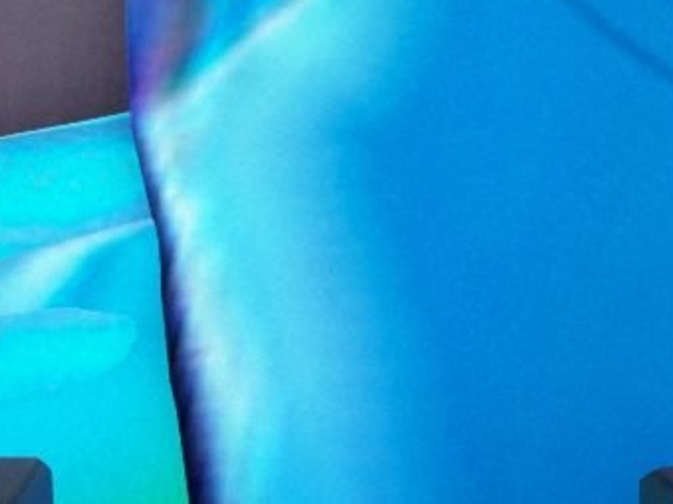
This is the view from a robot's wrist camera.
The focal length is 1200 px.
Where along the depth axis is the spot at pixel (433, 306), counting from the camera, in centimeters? 16.3 centimeters
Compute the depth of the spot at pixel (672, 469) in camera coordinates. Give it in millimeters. 101 millimeters
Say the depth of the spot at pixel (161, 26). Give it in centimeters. 17.9 centimeters
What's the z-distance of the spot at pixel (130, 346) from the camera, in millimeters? 163 millimeters
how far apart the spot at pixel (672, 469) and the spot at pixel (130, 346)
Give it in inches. 3.3 inches
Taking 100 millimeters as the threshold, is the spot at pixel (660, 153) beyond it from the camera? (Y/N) Y
